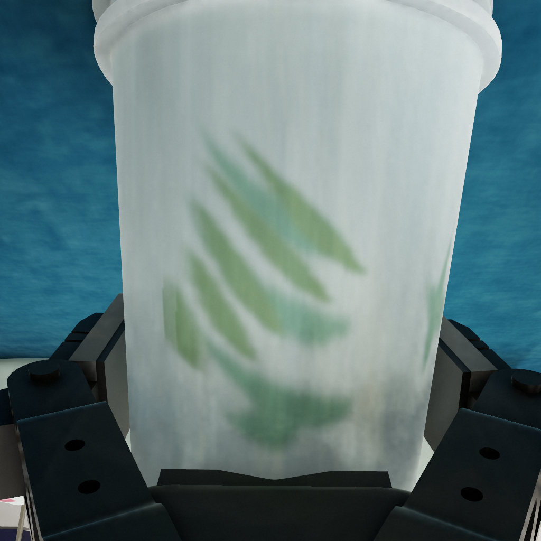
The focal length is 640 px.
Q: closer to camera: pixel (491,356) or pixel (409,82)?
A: pixel (409,82)
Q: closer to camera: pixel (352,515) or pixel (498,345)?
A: pixel (352,515)
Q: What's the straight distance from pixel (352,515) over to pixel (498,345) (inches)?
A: 11.7 inches
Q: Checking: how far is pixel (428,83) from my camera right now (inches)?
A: 3.7 inches
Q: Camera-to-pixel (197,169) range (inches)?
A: 3.7 inches
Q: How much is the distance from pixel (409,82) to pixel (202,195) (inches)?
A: 1.3 inches
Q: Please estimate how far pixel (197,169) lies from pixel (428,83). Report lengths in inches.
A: 1.4 inches
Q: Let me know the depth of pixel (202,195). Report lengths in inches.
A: 3.7 inches
